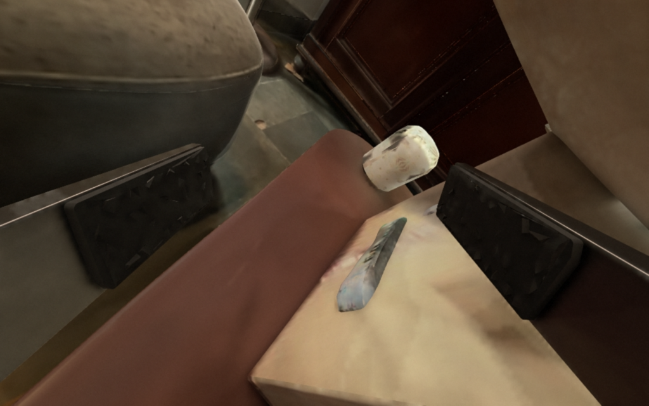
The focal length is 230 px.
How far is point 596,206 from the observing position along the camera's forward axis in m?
0.141

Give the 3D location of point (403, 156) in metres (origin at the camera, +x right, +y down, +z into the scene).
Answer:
(0.167, -0.099, 0.492)

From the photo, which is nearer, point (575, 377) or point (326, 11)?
point (575, 377)

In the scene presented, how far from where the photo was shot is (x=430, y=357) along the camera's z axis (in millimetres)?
127

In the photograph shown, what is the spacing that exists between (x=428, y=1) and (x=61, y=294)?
1347 millimetres

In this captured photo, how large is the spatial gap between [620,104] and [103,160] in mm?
531

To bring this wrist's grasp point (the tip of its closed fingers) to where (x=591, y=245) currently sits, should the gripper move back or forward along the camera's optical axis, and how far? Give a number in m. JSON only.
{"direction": "back", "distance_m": 0.052}

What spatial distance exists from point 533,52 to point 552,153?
0.099 meters

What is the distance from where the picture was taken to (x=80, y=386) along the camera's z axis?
17.3 centimetres

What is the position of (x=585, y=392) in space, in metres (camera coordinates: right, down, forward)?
(0.089, 0.064, 0.079)

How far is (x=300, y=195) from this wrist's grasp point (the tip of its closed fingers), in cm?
30.9

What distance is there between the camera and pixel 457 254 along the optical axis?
187 mm

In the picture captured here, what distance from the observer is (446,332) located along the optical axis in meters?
0.134

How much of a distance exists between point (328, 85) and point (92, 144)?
118.1 cm

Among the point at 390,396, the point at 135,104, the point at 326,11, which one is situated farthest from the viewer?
the point at 326,11

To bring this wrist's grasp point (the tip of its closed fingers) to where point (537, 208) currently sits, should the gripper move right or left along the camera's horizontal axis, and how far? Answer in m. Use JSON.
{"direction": "right", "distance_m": 0.050}

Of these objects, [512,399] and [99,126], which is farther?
[99,126]

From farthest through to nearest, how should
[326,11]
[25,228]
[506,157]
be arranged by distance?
1. [326,11]
2. [506,157]
3. [25,228]

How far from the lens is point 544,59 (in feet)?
0.554

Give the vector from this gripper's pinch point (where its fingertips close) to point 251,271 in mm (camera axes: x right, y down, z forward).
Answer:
(-92, 94, 195)

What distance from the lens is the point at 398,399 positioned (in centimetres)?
11.8

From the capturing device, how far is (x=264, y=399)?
239mm

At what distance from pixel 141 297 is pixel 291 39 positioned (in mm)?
1778

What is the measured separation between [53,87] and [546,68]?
1.539 feet

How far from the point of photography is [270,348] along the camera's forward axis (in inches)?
10.10

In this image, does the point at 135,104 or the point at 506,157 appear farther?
the point at 135,104

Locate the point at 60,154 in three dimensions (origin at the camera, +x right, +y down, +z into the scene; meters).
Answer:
(-0.350, -0.064, 0.309)
